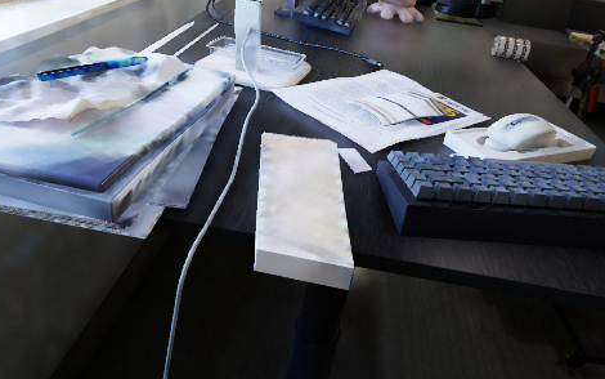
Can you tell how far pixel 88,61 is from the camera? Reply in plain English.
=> Estimated at 58.8 cm.
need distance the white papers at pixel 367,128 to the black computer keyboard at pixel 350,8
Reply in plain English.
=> I get 73.3 cm.
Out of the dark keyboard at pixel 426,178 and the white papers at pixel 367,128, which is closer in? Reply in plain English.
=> The dark keyboard.
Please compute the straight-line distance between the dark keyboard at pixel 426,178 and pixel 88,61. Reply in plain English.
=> It comes to 45.1 cm.
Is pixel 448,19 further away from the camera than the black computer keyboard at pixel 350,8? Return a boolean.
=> True
